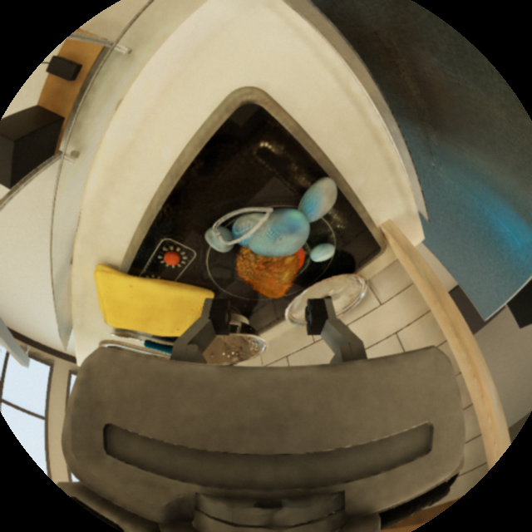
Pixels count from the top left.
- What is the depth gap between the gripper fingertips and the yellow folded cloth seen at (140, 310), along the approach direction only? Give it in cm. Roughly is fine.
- Approx. 2 centimeters.
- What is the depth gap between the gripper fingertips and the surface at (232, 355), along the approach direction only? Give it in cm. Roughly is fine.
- Approx. 3 centimeters.
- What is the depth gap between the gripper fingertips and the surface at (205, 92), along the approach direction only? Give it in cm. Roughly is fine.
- Approx. 3 centimeters.
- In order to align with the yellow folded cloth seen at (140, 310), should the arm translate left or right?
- Should be left.
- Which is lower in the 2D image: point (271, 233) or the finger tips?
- The finger tips are lower in the 2D image.
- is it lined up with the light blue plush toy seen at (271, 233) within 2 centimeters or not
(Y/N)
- N.
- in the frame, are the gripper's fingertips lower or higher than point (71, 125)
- In the frame, the gripper's fingertips appear lower than point (71, 125).
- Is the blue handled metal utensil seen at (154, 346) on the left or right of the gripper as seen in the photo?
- That's left.
